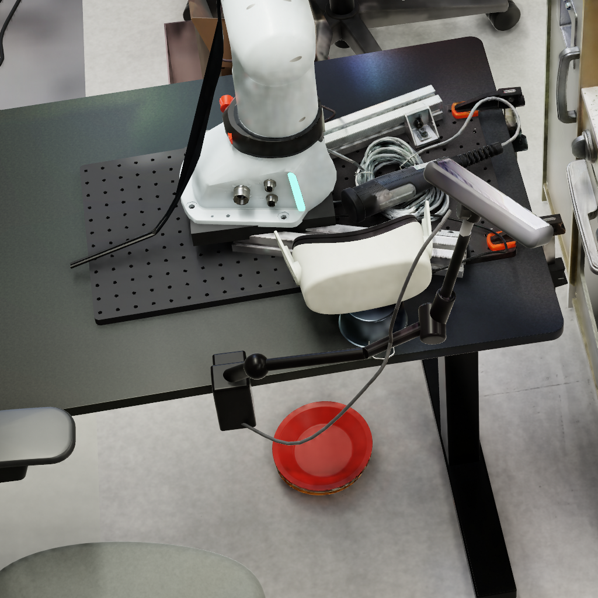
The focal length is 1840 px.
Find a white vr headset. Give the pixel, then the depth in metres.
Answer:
[376,282], 2.428 metres

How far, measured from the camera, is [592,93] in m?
2.982

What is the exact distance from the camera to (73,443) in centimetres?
239.8

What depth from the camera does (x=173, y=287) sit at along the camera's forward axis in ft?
8.517

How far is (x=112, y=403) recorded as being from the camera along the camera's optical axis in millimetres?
2498

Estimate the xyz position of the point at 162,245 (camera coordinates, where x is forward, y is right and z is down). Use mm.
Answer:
(2647, -196, -77)

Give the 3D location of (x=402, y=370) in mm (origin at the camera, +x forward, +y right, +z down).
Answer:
(3369, 188, 131)

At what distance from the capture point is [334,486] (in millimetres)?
3178

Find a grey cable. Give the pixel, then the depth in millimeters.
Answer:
[409, 155], 2686 millimeters

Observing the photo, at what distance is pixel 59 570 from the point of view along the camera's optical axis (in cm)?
256.1

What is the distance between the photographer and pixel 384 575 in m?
3.100

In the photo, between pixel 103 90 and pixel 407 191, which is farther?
pixel 103 90

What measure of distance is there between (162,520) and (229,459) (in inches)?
6.50

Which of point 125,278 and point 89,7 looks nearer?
point 125,278

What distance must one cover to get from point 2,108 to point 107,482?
999 millimetres

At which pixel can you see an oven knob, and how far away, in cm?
(580, 146), 297.3 cm

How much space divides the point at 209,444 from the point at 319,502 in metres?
0.238

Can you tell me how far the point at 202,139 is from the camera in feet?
8.284

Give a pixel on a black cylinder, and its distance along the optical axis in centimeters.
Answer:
[365, 199], 260.1 centimeters

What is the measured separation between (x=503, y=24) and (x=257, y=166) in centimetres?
150.3
